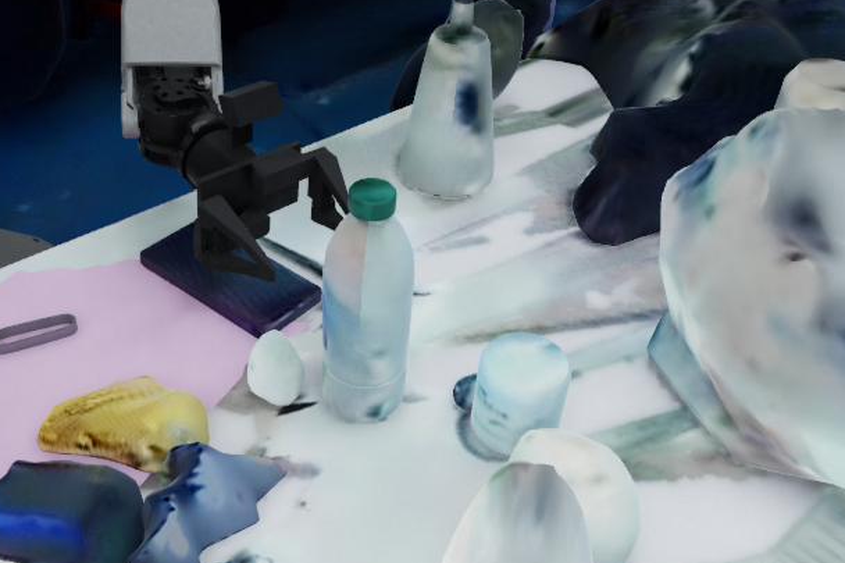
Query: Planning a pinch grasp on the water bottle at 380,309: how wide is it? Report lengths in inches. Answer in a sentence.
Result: Edge to edge, the water bottle at 380,309 spans 2.6 inches.
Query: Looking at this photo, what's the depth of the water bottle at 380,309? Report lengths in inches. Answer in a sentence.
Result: The z-distance from the camera to the water bottle at 380,309 is 26.4 inches.
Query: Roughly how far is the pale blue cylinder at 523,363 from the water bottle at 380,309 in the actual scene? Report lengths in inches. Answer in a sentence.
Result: The water bottle at 380,309 lies at a distance from the pale blue cylinder at 523,363 of about 4.8 inches.
